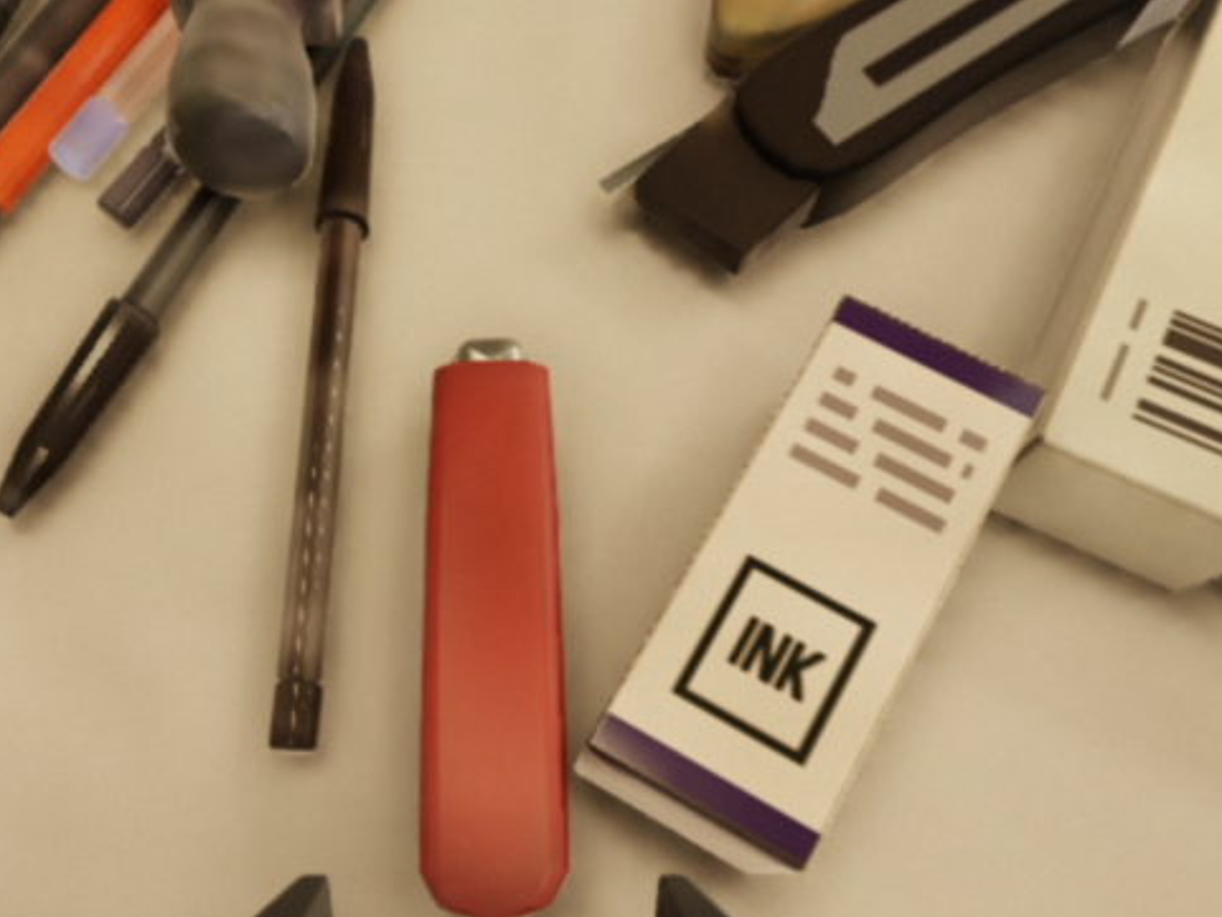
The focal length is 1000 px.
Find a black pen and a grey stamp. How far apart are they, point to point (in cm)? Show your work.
Black pen: pixel (351, 110), depth ~ 19.8 cm
Grey stamp: pixel (245, 130), depth ~ 17.3 cm
Difference in the image plane ~ 2.2 cm
Depth difference = 19.8 - 17.3 = 2.5 cm
Straight-line distance = sqrt(difference in the image plane**2 + depth difference**2) = sqrt(2.2**2 + 2.5**2) = 3.3 cm
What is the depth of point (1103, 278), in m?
0.165
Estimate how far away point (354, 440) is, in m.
0.190
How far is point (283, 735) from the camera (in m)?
0.167
